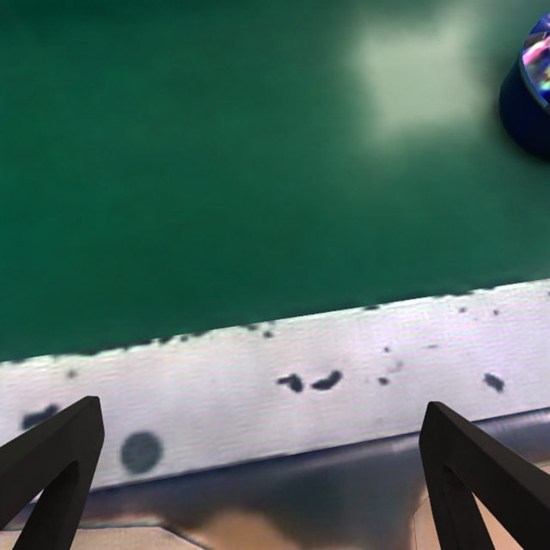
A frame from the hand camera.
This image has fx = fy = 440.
the spot at pixel (353,132) range from camera - 0.216 meters
camera depth of the spot at pixel (333,187) - 0.203 meters
the spot at pixel (203,163) depth - 0.205 meters
dist the spot at pixel (355,174) to the spot at pixel (333,187) - 0.013 meters
Euclidean distance the spot at pixel (353,132) to the spot at pixel (508,265) - 0.094 meters
